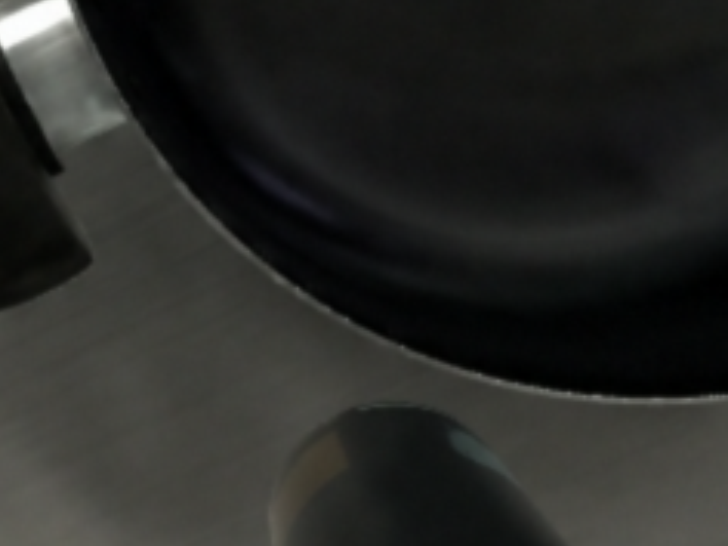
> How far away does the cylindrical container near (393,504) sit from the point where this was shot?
6 in or so.
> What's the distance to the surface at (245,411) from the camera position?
Its depth is about 13 in.
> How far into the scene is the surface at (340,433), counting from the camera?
The camera is 7 in from the surface at (340,433).
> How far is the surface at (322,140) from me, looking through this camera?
Estimated at 13 in.
